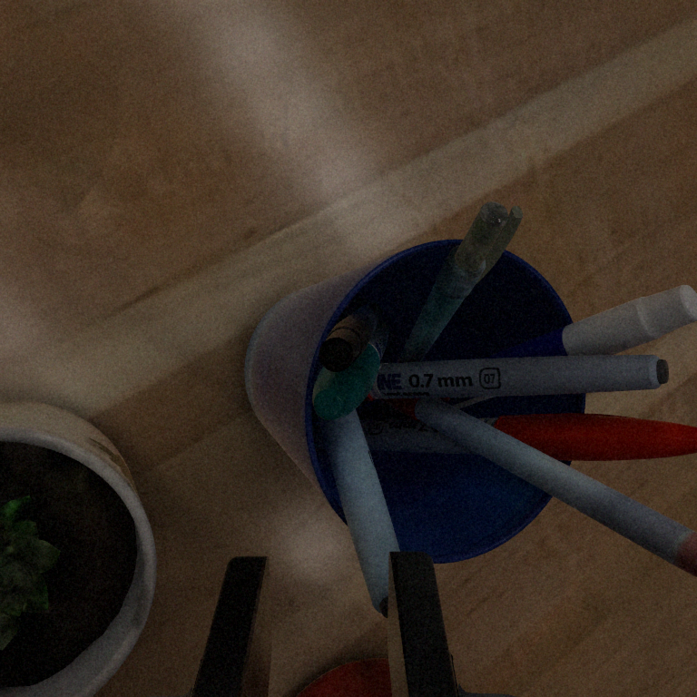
How far does the black pen near <354, 338> lie from the point of view of this shot? (in meters) Reply in plain English.
=> In camera coordinates, the black pen near <354, 338> has a depth of 0.11 metres.
camera to the white pen near <609, 505> distance pls
(in meters) Reply in plain English.
=> In camera coordinates, the white pen near <609, 505> has a depth of 0.14 metres.
How far is the translucent writing utensil near <481, 253> from me, looking through this camera? (in meters) Reply in plain English.
=> In camera coordinates, the translucent writing utensil near <481, 253> has a depth of 0.15 metres.
How far from the camera would you say the marker near <555, 370> is? (in meters) Reply in plain English.
=> Measured from the camera, the marker near <555, 370> is 0.16 metres away.
Which one is farther, camera-wise: pixel <50, 476> or pixel <72, 245>? Reply in plain English.
=> As for pixel <50, 476> and pixel <72, 245>, the farther away is pixel <72, 245>.
Distance, pixel <507, 81> to the black pen near <354, 338>? (in meters) Reply in plain English.
=> As the crow flies, pixel <507, 81> to the black pen near <354, 338> is 0.21 metres.
